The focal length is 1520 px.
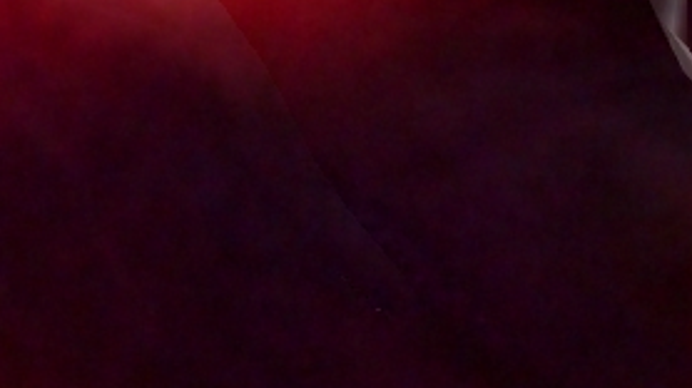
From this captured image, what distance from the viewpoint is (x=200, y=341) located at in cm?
9.0

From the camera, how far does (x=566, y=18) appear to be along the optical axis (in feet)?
0.417

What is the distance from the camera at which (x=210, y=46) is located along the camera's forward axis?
11.0 cm

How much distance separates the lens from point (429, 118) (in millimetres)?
115

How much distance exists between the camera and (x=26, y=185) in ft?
0.312

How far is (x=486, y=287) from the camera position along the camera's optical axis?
10.1cm

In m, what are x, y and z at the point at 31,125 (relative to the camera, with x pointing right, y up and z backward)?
(-0.020, 0.004, -0.097)

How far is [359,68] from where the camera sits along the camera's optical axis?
0.380ft

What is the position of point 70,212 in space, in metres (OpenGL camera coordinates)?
(-0.017, -0.001, -0.095)

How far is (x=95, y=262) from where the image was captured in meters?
0.094

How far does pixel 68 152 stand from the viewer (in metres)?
0.097

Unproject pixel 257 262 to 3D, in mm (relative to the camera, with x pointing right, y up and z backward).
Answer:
(-6, -4, -95)
